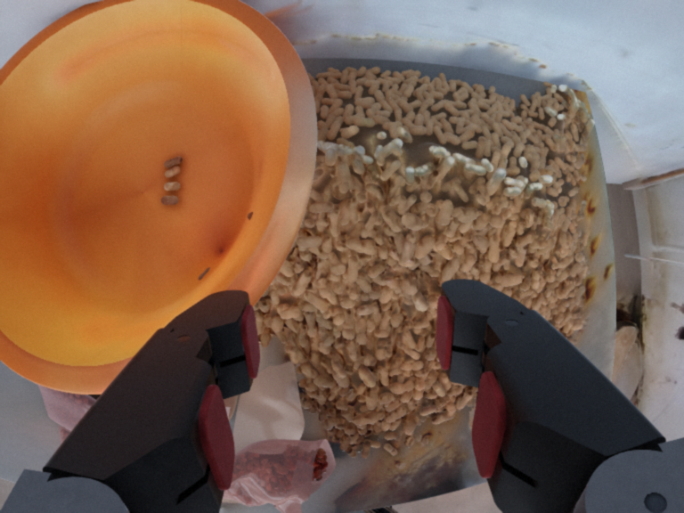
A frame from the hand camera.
**Compare the depth of point 242,260 and point 520,262. Which is farther?**
It would be point 520,262.

**Compare the depth of point 186,311 and point 148,409. Which is farther?**
It would be point 186,311.

**Compare the depth of point 183,399 and point 165,233. Which is farther?**
It would be point 165,233.

**So how far is point 478,351 from point 186,311?**
Looks like 14.1 cm.

